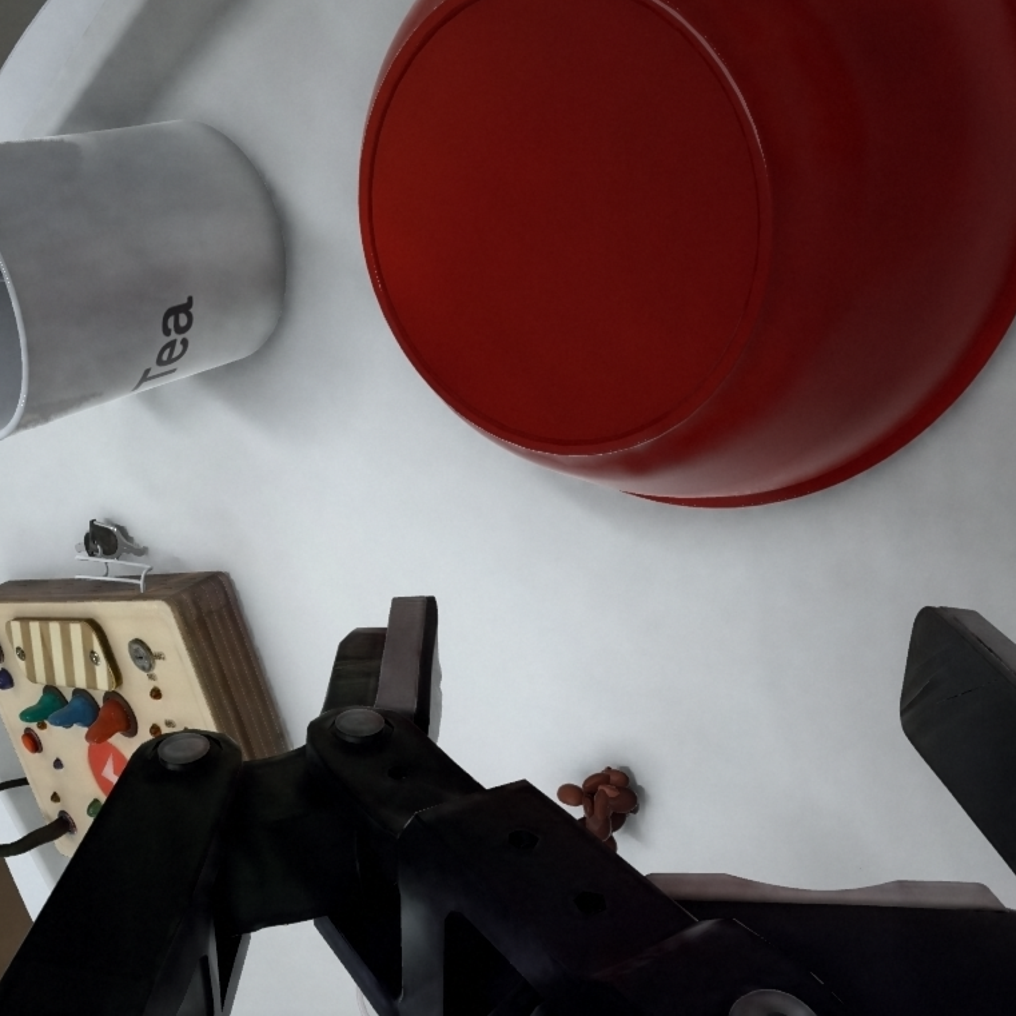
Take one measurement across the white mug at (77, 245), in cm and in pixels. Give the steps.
Actual size: about 7.8 cm
Edges: (63, 134), (97, 405)
Size in pixels = sqrt((97 - 63)^2 + (405 - 134)^2) = 273 px
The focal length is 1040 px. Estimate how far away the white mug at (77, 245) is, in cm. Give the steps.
Depth = focal length * actual size / size in pixels = 1040 * 7.8 / 273 = 29.7 cm
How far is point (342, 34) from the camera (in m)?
0.293
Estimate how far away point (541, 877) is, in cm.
8.4
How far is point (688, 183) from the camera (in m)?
0.189
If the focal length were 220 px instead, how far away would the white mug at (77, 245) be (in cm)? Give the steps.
Depth = focal length * actual size / size in pixels = 220 * 7.8 / 273 = 6.3 cm
